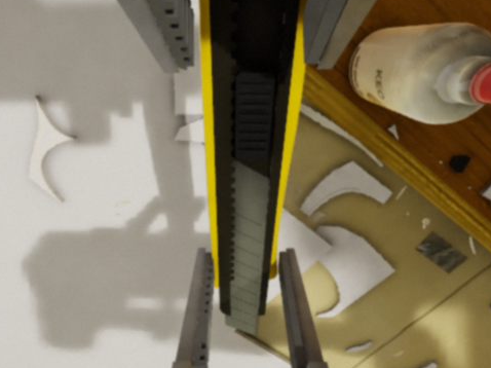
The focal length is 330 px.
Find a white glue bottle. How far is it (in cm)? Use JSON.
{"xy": [415, 56], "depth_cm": 17.7}
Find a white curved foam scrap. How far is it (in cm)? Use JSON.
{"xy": [369, 185], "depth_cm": 30.4}
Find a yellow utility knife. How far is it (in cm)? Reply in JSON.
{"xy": [248, 16], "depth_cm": 8.9}
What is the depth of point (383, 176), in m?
0.305
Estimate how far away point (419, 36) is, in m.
0.182
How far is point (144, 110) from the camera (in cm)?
27.4
